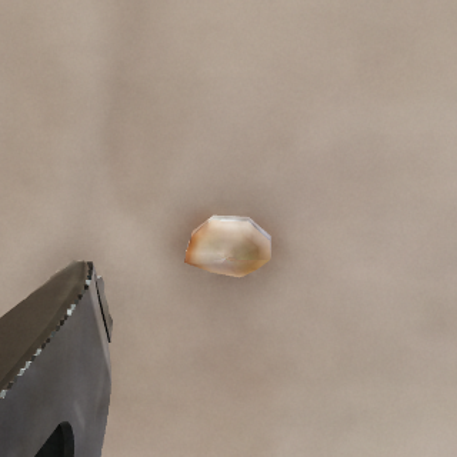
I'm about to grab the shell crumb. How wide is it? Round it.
0.01 m
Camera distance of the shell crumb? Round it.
0.11 m
